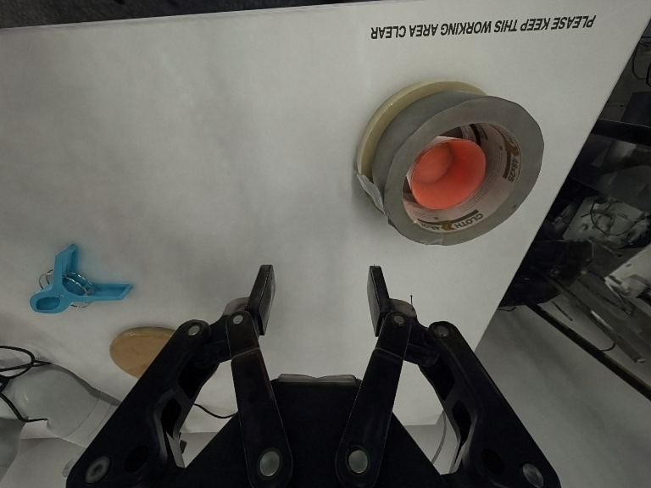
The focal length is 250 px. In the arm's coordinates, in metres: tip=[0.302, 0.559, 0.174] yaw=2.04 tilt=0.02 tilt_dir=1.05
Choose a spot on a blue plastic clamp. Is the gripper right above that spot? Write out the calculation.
Blue plastic clamp: pixel (69, 291)
Where the gripper would land: (320, 198)
Gap right in the image ≈ -0.305 m
Gap up in the image ≈ -0.112 m
Image right, in the arm's axes = (cos(yaw), sin(yaw)) = (cos(2.04), sin(2.04)) = (-0.452, 0.892)
Image up, in the arm's axes = (-sin(yaw), cos(yaw)) = (-0.892, -0.452)
Move = gap right × image right + gap up × image up = -0.305 × (-0.452, 0.892) + (-0.112) × (-0.892, -0.452) = (0.238, -0.221) m
New position = tip + move = (0.302, 0.559) + (0.238, -0.221) = (0.540, 0.338) m
Length of the move = √(0.238² + (-0.221)²) = 0.325 m
Lined up (within 0.02 m)? 0.325 ≥ 0.02, so no
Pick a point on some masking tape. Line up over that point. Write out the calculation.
Masking tape: pixel (394, 102)
Where the gripper would land: (320, 198)
Gap right in the image ≈ 0.056 m
Gap up in the image ≈ 0.088 m
Image right, in the arm's axes = (cos(yaw), sin(yaw)) = (cos(2.04), sin(2.04)) = (-0.452, 0.892)
Image up, in the arm's axes = (-sin(yaw), cos(yaw)) = (-0.892, -0.452)
Move = gap right × image right + gap up × image up = 0.056 × (-0.452, 0.892) + 0.088 × (-0.892, -0.452) = (-0.104, 0.010) m
New position = tip + move = (0.302, 0.559) + (-0.104, 0.010) = (0.198, 0.569) m
Length of the move = √((-0.104)² + 0.010²) = 0.104 m
Already lined up (within 0.02 m)? 0.104 ≥ 0.02, so no
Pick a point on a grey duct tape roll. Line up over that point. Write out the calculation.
Grey duct tape roll: pixel (426, 115)
Where the gripper would land: (320, 198)
Gap right in the image ≈ 0.065 m
Gap up in the image ≈ 0.086 m
Image right, in the arm's axes = (cos(yaw), sin(yaw)) = (cos(2.04), sin(2.04)) = (-0.452, 0.892)
Image up, in the arm's axes = (-sin(yaw), cos(yaw)) = (-0.892, -0.452)
Move = gap right × image right + gap up × image up = 0.065 × (-0.452, 0.892) + 0.086 × (-0.892, -0.452) = (-0.106, 0.019) m
New position = tip + move = (0.302, 0.559) + (-0.106, 0.019) = (0.196, 0.578) m
Length of the move = √((-0.106)² + 0.019²) = 0.108 m
Already lined up (within 0.02 m)? 0.108 ≥ 0.02, so no
